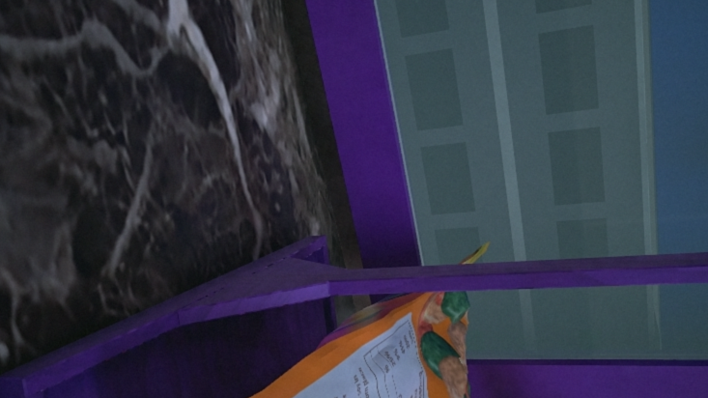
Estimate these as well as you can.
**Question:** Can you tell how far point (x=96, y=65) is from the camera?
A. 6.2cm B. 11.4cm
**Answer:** B.

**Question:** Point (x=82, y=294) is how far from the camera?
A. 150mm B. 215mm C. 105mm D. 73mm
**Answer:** C.

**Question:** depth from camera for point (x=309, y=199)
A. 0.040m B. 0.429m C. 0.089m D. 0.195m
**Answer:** D.

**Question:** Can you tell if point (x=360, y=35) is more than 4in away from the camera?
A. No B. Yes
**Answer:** B.

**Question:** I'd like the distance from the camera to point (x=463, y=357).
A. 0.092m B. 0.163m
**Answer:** B.

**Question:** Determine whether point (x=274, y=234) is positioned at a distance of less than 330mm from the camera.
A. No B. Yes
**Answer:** B.

